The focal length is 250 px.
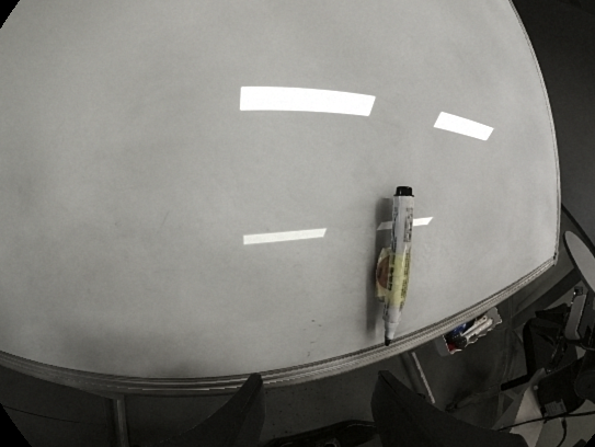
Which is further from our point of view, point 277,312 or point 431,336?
point 431,336

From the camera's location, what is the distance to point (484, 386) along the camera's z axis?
843 mm

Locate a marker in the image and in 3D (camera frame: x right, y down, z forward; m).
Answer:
[389,281], at (0.069, 0.044, 0.176)

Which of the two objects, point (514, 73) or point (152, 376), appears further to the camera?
point (514, 73)

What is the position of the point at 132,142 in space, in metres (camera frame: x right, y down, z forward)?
(-0.114, -0.054, 0.138)

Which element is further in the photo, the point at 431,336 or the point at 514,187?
the point at 514,187

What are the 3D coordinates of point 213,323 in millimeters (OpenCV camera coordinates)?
(-61, 73, 163)

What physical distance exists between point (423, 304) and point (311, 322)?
118mm

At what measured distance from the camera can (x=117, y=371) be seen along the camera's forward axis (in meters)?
0.14

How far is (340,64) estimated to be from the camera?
17.3 cm

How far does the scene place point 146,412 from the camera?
646 mm

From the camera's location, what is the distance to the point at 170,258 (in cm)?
15.2

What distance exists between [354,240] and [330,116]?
97 mm

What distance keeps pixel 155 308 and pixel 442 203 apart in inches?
10.34

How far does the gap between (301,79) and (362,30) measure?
9.1 cm

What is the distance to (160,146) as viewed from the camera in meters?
0.14

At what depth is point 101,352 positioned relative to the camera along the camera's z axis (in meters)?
0.14

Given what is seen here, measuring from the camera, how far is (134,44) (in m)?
0.13
